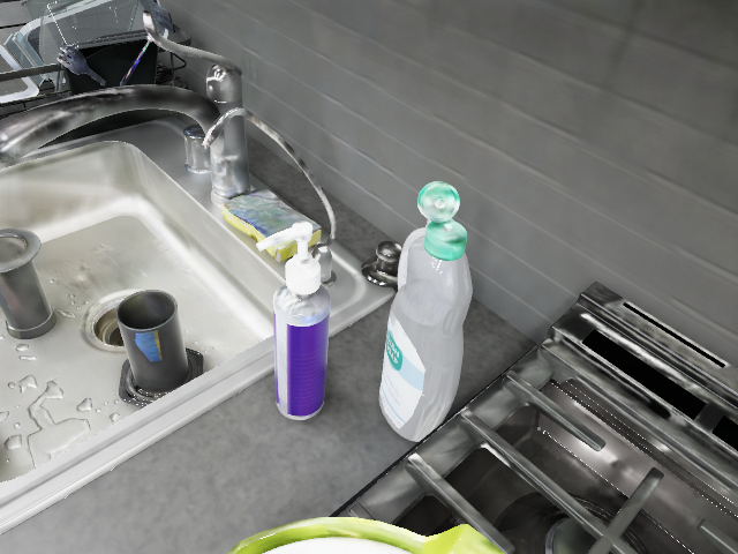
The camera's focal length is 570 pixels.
Find the depth of the stove grate at column 539, row 369. Measure in metres. Answer: 0.502
Give me the depth of the tap spout at column 62, row 113. Measure in metres. Answer: 0.554
Does the point at column 273, row 62 or the point at column 338, row 496 sit farther from the camera? Answer: point at column 273, row 62
Checking: how far is the dish soap bottle at column 411, row 344 from my camera right now? Measure in metres. Answer: 0.463
Tell me which of the point at column 174, row 186 and the purple soap pump bottle at column 299, row 379 sits nearer to the lens. Answer: purple soap pump bottle at column 299, row 379
How far does the camera sit from the point at column 114, row 526? Measure in metres. Answer: 0.457
